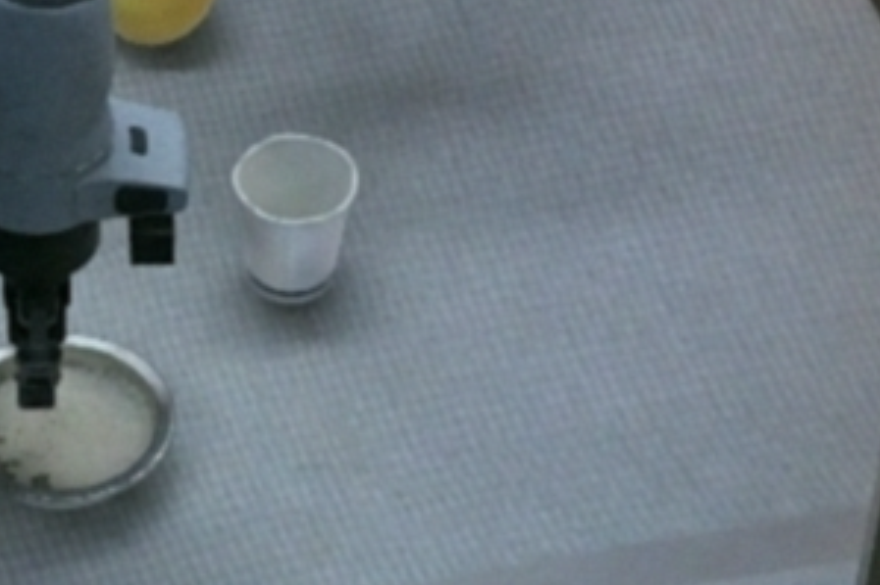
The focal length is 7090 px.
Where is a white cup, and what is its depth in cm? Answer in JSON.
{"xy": [298, 254], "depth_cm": 430.2}
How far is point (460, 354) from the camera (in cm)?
431.4
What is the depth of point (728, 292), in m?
4.34
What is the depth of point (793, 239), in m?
4.37
